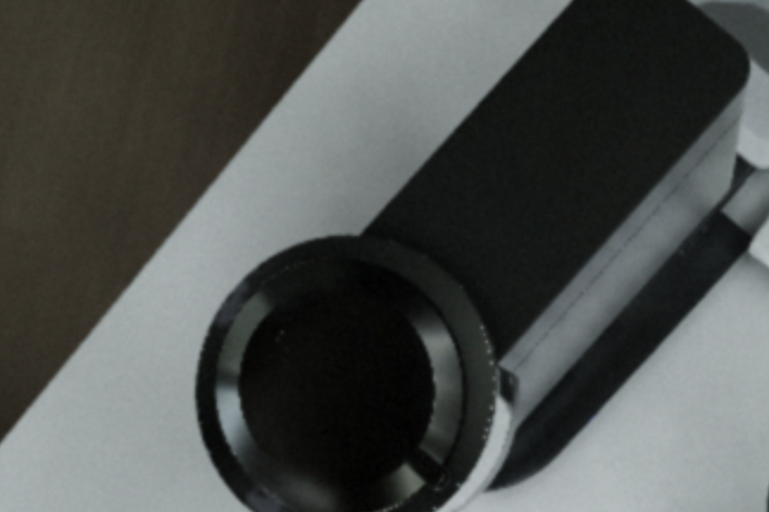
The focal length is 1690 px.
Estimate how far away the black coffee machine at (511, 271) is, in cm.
71.0
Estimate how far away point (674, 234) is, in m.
0.919
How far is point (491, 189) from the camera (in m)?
0.722
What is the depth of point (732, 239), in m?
0.995
